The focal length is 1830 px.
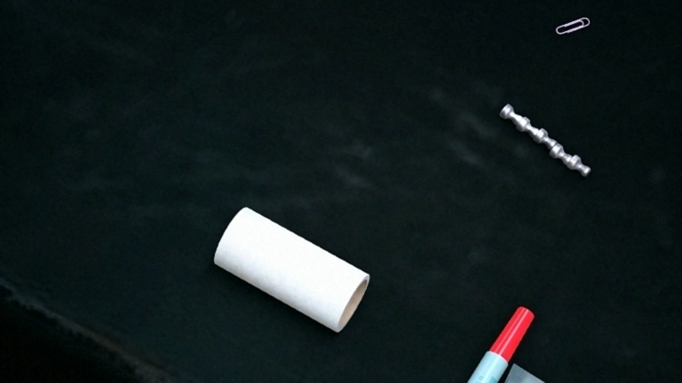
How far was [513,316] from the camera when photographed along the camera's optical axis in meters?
1.28

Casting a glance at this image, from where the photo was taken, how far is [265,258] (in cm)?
126.2

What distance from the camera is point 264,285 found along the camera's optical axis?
1.27 meters

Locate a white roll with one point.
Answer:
(321,293)

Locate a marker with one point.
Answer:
(497, 365)

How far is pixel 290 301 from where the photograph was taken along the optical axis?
4.155 ft

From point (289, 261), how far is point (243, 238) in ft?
0.12

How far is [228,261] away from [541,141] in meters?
0.25

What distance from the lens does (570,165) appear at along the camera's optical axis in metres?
1.34

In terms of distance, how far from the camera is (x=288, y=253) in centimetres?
126.1

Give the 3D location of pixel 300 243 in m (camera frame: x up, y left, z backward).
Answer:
(-0.036, 0.028, -1.269)

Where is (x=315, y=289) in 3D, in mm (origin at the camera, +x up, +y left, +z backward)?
(-67, 17, -1254)

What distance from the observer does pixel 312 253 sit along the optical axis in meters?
1.26

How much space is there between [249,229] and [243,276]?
0.111 feet

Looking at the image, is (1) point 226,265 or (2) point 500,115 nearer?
(1) point 226,265

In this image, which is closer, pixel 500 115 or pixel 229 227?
pixel 229 227

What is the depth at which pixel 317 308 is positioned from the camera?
1257 millimetres

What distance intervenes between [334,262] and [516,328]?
0.444 ft
